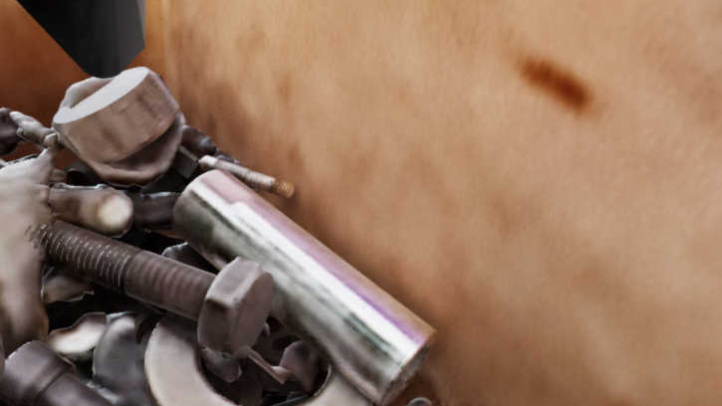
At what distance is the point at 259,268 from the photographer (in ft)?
0.383

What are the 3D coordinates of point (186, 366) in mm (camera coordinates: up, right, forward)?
(-31, -33, 118)

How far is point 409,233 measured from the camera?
125mm

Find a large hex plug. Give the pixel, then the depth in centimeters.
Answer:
(130, 110), 13.5 centimeters

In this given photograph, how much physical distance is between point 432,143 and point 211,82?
82 mm

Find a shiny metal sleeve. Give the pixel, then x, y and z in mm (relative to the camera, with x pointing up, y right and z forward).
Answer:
(213,199), at (1, -32, 136)

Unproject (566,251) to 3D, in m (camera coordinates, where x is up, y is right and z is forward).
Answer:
(-0.007, 0.031, 0.095)

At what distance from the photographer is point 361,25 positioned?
11.3 cm

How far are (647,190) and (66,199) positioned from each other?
0.381ft

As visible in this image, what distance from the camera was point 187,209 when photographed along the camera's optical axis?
137 mm

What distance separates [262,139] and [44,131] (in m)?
0.050

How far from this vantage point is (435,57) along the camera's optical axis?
101 mm

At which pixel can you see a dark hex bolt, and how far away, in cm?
(206, 299), 11.2 cm

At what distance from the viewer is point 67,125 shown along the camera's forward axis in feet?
0.443

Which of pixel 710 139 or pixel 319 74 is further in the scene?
pixel 319 74

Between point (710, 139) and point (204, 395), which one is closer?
point (710, 139)

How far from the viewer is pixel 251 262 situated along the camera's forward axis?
0.117 metres

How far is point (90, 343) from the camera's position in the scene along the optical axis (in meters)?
0.131

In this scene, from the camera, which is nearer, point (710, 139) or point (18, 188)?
point (710, 139)

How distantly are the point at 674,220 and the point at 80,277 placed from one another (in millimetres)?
108
